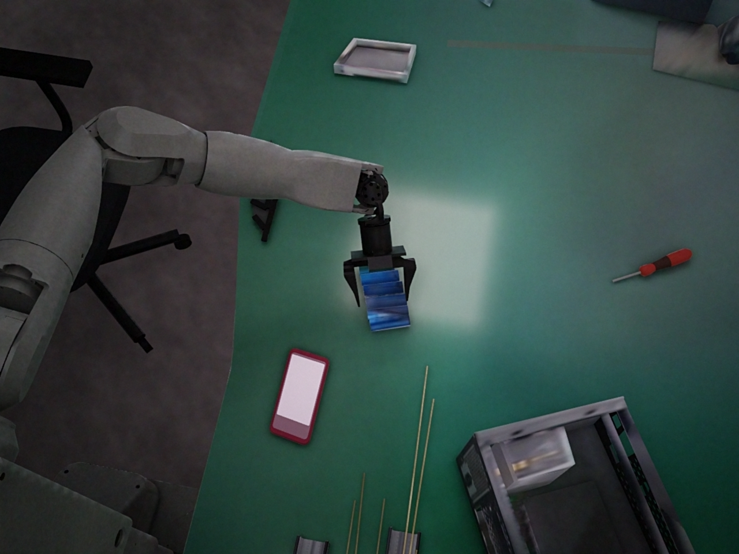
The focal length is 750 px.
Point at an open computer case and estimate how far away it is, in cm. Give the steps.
Position in the image: (526, 478)
Edge pixels: (474, 519), (658, 475)
Span in pixels = √((658 − 474)² + (519 − 475)²) = 189 px
Physical span ≈ 32.9 cm
Distance from the camera = focal length × physical span / span in pixels = 750 × 32.9 / 189 = 130.6 cm
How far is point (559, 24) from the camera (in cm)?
187.2
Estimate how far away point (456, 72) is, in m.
1.812
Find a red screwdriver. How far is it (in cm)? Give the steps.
Position in the image: (685, 255)
Edge pixels: (612, 281), (691, 252)
Span in pixels = √((691 − 612)² + (281 − 252)²) = 84 px
Physical span ≈ 17.6 cm
Distance from the camera = focal length × physical span / span in pixels = 750 × 17.6 / 84 = 157.1 cm
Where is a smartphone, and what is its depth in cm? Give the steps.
Position in the image: (304, 366)
Edge pixels: (288, 439), (311, 353)
Span in pixels = √((311 − 288)² + (439 − 353)²) = 89 px
Physical span ≈ 17.7 cm
Distance from the camera = focal length × physical span / span in pixels = 750 × 17.7 / 89 = 149.2 cm
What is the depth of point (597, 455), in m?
1.399
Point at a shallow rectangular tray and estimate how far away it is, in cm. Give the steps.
Position in the image: (374, 55)
Edge pixels: (341, 54), (412, 64)
Span in pixels = √((412 − 341)² + (64 − 54)²) = 72 px
Physical span ≈ 17.3 cm
Distance from the camera = focal length × physical span / span in pixels = 750 × 17.3 / 72 = 180.2 cm
